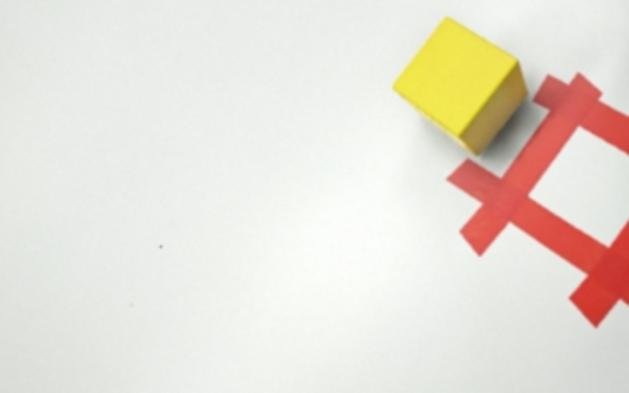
What distance separates the yellow block @ (469, 105) from point (118, 306), in cm? Digits only.
30.7
Measure how far point (134, 161) and point (404, 239) are from each other. [cm] Digits only.
24.2
Camera distance of the yellow block @ (469, 105), in cm? Digits only.
22.4
Give the 3D distance separating point (164, 103) and point (434, 306). [cm] Digits only.
27.2
Check whether the distance from the camera to point (164, 103) exceeds 30 cm.
Yes
Which one is farther, camera-wise: point (315, 101) or point (118, 306)?
point (118, 306)
Hey, which is nearer the camera, point (434, 306) or point (203, 250)?
point (434, 306)
